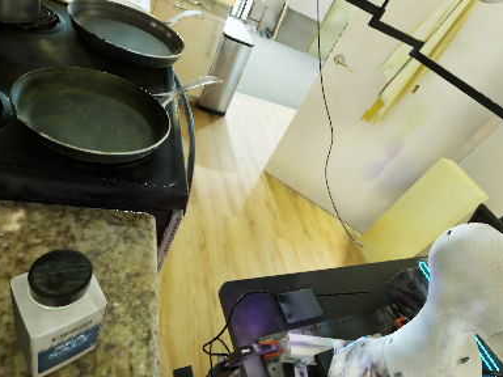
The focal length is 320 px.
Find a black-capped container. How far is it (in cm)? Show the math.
Location: (46, 354)
Endpoints: (14, 327), (104, 315)
Apparent span = sqrt((104 - 14)^2 + (327 - 315)^2) = 91 px
Physical span ≈ 10.2 cm
Depth = focal length * physical span / apparent span = 320 * 10.2 / 91 = 35.9 cm
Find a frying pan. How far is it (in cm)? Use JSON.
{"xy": [68, 96], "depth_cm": 65.2}
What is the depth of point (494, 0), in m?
0.253
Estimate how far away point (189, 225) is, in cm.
182.4
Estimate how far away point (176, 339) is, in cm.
136.0
